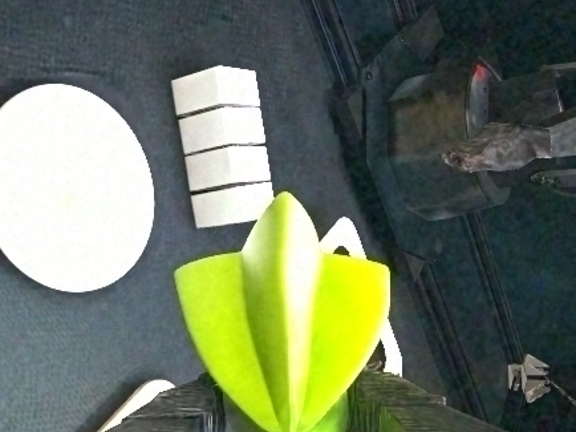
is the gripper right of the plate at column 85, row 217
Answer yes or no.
Yes.
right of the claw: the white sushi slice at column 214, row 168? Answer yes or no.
No.
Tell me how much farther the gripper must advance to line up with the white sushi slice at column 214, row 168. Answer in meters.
0.252 m.
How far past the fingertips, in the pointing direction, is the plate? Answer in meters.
0.192 m.
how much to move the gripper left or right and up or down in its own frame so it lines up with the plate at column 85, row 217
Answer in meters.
0.094 m left / 0.036 m down.
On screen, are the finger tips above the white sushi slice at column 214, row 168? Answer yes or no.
No.
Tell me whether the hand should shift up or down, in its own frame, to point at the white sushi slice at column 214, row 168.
Down.
